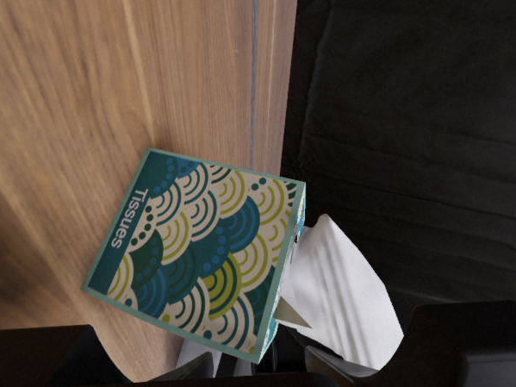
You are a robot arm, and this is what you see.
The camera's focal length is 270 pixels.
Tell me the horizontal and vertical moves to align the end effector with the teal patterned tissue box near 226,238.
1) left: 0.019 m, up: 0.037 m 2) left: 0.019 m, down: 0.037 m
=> 1
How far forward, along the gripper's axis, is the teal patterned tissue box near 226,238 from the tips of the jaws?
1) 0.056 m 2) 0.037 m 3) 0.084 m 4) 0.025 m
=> 1
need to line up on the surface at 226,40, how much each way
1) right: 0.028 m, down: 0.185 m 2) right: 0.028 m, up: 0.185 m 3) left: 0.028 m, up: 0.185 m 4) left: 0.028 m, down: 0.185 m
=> 3
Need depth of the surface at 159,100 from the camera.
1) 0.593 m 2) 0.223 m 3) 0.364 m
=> 2
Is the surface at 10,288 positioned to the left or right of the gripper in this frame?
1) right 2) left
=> 2
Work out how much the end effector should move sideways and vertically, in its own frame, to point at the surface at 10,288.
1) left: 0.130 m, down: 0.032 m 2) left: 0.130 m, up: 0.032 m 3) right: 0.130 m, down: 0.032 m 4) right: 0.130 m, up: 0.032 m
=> 2
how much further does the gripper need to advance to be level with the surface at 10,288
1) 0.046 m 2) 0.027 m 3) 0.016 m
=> 3
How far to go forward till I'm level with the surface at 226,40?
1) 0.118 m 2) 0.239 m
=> 2
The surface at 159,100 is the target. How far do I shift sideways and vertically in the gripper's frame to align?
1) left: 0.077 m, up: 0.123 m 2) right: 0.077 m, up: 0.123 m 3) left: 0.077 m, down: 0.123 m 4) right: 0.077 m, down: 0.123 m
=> 1
